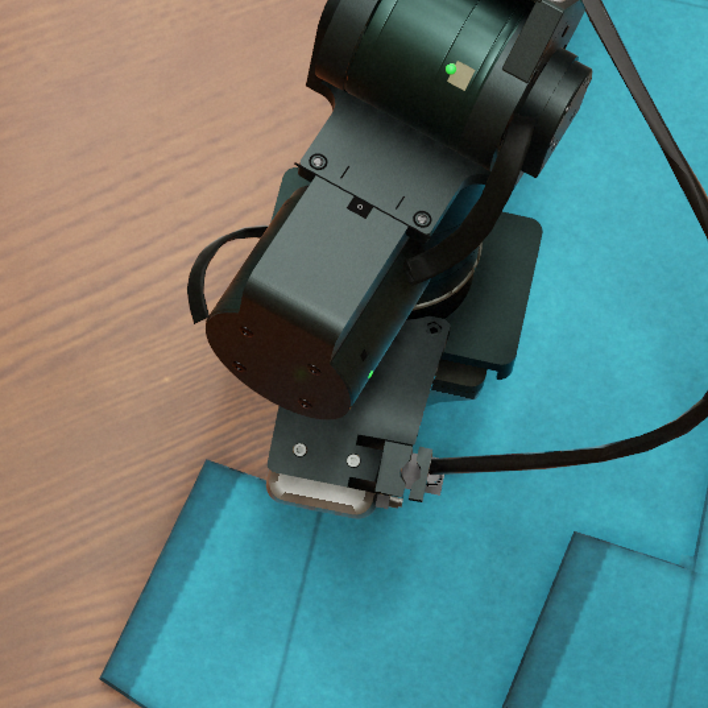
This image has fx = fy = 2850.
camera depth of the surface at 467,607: 117 cm.
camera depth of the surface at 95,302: 120 cm.
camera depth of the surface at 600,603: 116 cm.
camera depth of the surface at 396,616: 116 cm.
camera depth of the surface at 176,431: 119 cm.
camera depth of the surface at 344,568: 117 cm.
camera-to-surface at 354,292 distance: 93 cm.
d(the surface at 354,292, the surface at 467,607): 27 cm.
